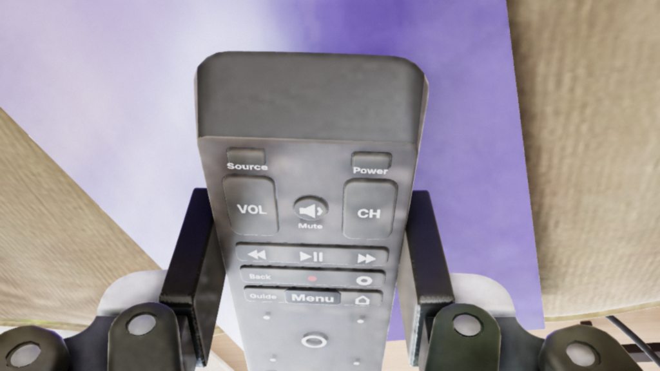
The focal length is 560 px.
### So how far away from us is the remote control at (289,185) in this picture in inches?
Depth: 4.5 inches.

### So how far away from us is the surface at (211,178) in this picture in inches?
Depth: 4.5 inches.

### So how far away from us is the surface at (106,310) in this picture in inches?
Depth: 4.3 inches.

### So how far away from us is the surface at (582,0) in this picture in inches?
Depth: 5.8 inches.

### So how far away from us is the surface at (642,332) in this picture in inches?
Depth: 57.1 inches.

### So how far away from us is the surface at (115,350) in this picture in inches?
Depth: 3.7 inches.

